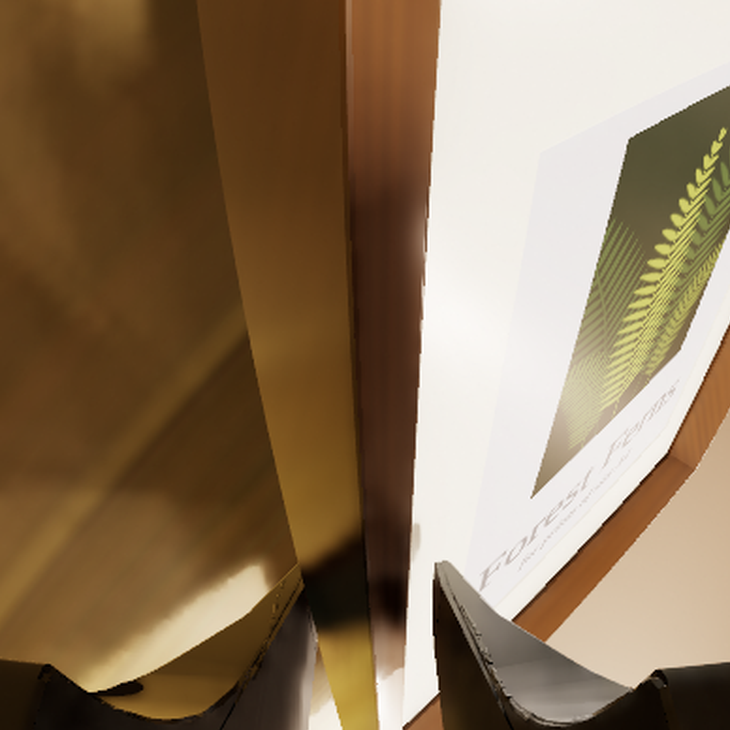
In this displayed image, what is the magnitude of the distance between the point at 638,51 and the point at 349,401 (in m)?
0.074

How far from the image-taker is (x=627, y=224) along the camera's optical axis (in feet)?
0.444

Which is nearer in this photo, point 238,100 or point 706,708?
point 706,708

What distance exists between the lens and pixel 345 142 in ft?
0.154

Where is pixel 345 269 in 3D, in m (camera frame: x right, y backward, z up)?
(-0.002, -0.056, 0.007)

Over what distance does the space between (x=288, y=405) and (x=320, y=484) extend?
1.2cm

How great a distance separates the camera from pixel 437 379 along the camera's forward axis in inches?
4.45

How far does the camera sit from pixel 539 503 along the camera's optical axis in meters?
0.209

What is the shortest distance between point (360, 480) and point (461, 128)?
0.137ft

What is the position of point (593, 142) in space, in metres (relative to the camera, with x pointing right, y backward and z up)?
(0.035, -0.107, 0.036)

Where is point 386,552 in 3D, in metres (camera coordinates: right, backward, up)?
(0.003, -0.092, -0.024)

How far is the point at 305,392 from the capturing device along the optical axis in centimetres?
7.5

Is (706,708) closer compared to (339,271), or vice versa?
(706,708)

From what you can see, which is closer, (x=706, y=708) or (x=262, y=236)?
(x=706, y=708)

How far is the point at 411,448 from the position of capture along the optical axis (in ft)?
0.258

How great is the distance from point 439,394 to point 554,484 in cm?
10.8

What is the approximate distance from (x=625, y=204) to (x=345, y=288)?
0.091 meters

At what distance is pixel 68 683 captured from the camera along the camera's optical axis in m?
0.037

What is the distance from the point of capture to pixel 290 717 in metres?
0.108

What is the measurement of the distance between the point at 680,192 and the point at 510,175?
0.074 m

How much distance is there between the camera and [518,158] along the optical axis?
93 millimetres
